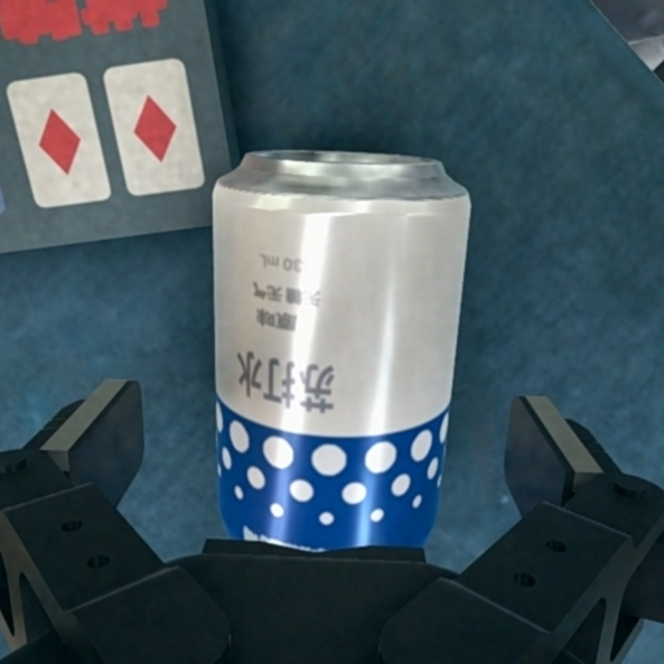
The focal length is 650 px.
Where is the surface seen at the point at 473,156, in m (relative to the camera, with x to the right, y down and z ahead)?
(0.042, -0.052, 0.195)

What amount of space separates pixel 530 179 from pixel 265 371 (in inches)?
4.07

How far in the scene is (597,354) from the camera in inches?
8.41

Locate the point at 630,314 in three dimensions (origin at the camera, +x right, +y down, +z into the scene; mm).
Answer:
(95, -6, 209)

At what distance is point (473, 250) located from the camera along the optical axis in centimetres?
20.4

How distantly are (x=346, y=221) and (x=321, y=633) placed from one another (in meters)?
0.08

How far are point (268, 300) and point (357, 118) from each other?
0.250 feet

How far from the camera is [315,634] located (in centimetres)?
7.5

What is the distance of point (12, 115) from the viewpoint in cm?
17.8

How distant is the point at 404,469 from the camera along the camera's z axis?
0.16m

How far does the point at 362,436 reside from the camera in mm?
153

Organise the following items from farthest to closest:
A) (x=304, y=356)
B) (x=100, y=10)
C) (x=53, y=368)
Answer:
(x=53, y=368), (x=100, y=10), (x=304, y=356)

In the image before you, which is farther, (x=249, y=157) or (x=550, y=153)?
(x=550, y=153)

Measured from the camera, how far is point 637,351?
8.38 inches

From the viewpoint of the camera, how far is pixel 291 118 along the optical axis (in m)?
0.19

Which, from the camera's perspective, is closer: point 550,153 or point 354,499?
point 354,499

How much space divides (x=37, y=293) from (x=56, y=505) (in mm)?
142
